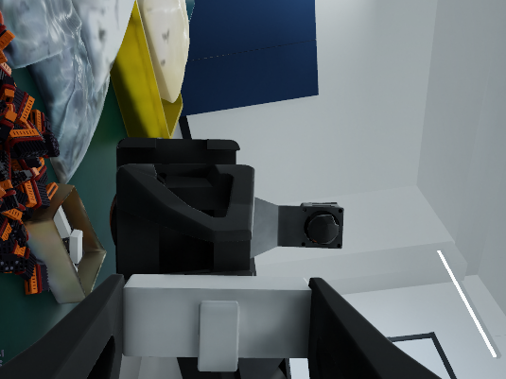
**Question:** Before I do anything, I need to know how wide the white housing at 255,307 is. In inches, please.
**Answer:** 0.9 in

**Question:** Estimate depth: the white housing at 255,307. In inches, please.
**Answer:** 4.2 in

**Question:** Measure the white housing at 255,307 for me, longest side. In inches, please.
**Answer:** 1.8 in

